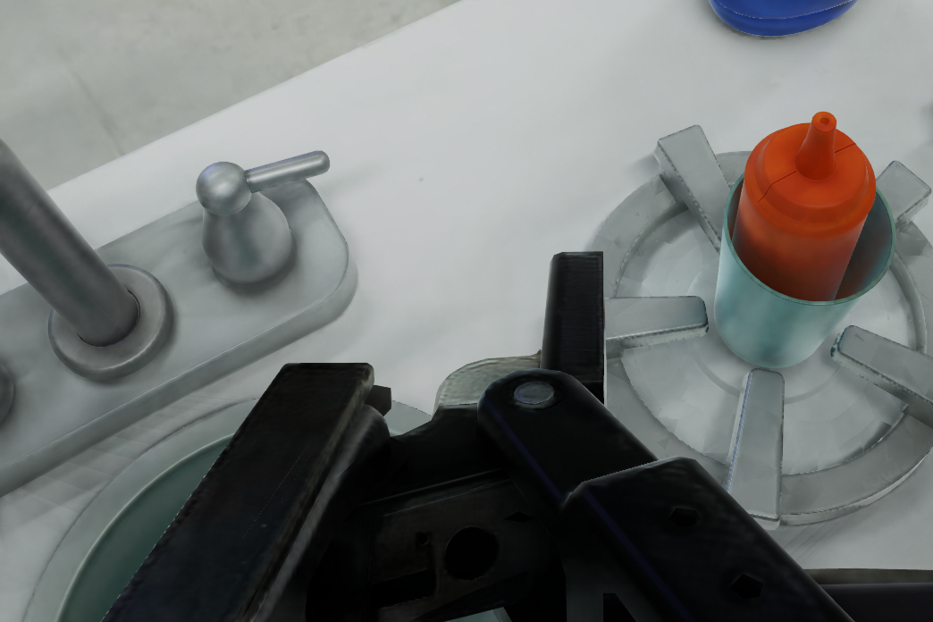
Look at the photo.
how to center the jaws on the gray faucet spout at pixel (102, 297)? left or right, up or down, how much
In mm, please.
Translate 177 mm to the left and 78 mm down.
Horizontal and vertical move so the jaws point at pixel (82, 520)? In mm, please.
That's 188 mm to the left and 149 mm down.
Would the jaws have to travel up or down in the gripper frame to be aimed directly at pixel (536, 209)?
For pointing at pixel (536, 209), the required vertical shift in the end effector's frame is down.
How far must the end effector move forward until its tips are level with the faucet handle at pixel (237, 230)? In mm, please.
176 mm along the approach axis.
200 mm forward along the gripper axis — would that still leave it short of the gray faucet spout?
No
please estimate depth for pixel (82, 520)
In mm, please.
360 mm.
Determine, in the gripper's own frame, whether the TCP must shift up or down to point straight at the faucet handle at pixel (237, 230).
In gripper coordinates, pointing straight at the faucet handle at pixel (237, 230) requires the gripper to move down.
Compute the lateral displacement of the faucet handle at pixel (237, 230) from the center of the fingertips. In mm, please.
It's 140 mm to the left.
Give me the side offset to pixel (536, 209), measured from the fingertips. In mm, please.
Something like 50 mm to the left.
